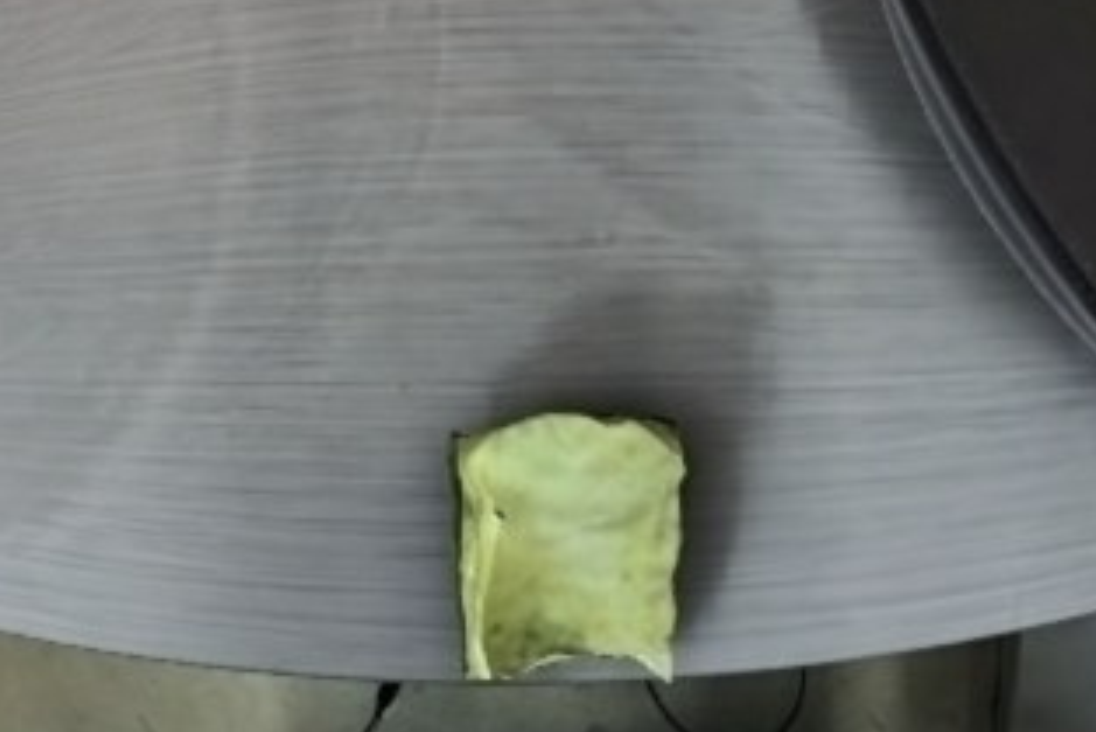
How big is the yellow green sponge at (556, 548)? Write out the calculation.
Real size: about 5.4 cm
Edges: (452, 548), (678, 548)
Size in the image = 678 - 452 = 226 px
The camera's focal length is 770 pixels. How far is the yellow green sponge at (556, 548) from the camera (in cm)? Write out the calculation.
Distance from the camera = focal length * real size / size in the image = 770 * 5.4 / 226 = 18.4 cm
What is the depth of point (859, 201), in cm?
20.8
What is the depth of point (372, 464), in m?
0.196
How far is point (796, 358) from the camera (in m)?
0.200
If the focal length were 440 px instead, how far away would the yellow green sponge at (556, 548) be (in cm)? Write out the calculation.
Distance from the camera = focal length * real size / size in the image = 440 * 5.4 / 226 = 10.5 cm
